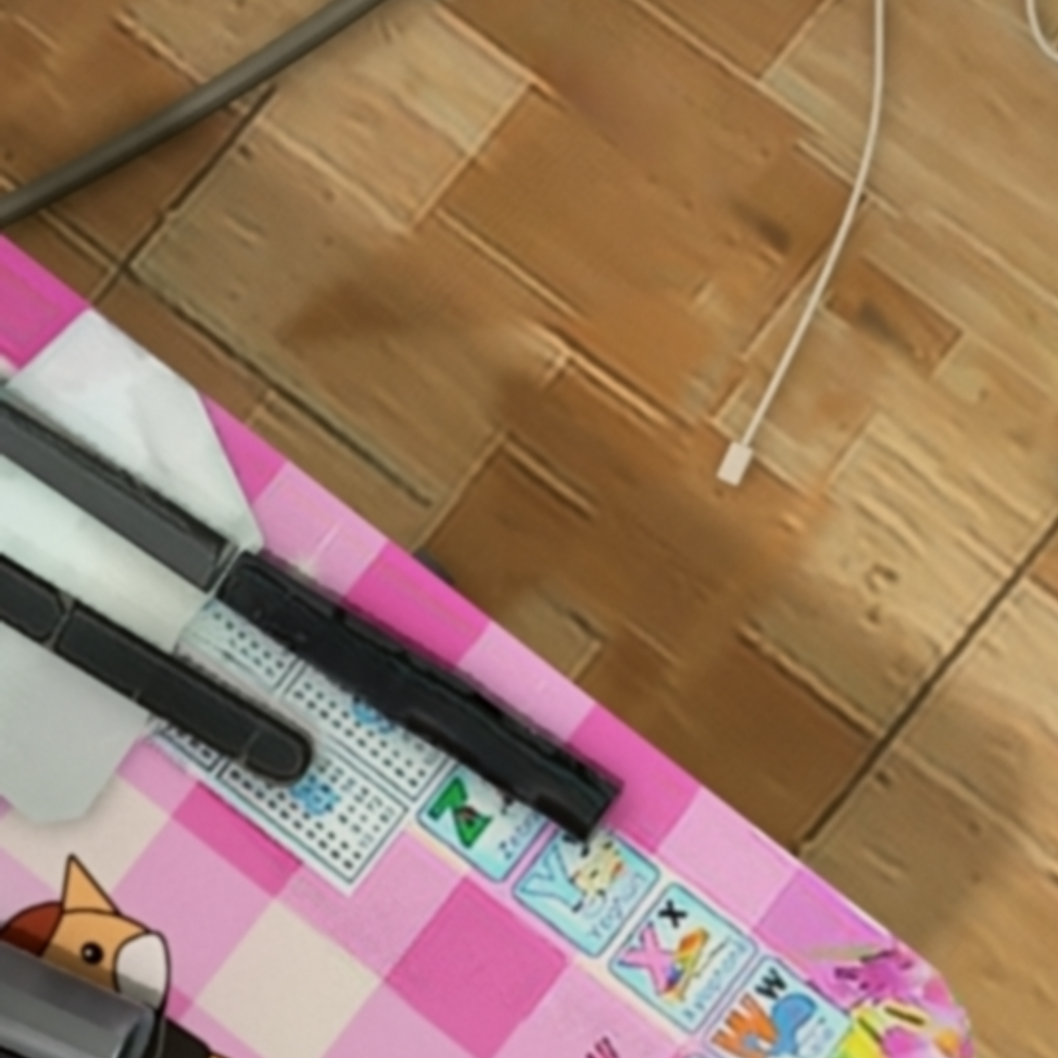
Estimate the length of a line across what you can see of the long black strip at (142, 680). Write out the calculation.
Actual size ≈ 1.8 cm
Edges: (130, 700), (161, 650)
Size in pixels = √((161 − 130)² + (700 − 650)²) = 59 px
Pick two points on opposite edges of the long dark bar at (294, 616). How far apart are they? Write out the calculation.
Actual size ≈ 1.9 cm
Edges: (278, 642), (311, 590)
Size in pixels = √((311 − 278)² + (642 − 590)²) = 62 px
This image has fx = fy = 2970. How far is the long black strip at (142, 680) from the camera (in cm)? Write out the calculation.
Distance from the camera = focal length × actual size / size in pixels = 2970 × 1.8 / 59 = 90.6 cm
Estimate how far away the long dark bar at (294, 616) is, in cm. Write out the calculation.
Distance from the camera = focal length × actual size / size in pixels = 2970 × 1.9 / 62 = 91.0 cm
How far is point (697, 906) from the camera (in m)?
0.899
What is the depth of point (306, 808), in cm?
91.4
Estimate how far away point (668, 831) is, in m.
0.903
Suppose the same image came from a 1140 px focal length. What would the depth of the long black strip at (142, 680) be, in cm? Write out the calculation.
Distance from the camera = focal length × actual size / size in pixels = 1140 × 1.8 / 59 = 34.8 cm
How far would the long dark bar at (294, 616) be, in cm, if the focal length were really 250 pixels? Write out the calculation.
Distance from the camera = focal length × actual size / size in pixels = 250 × 1.9 / 62 = 7.7 cm
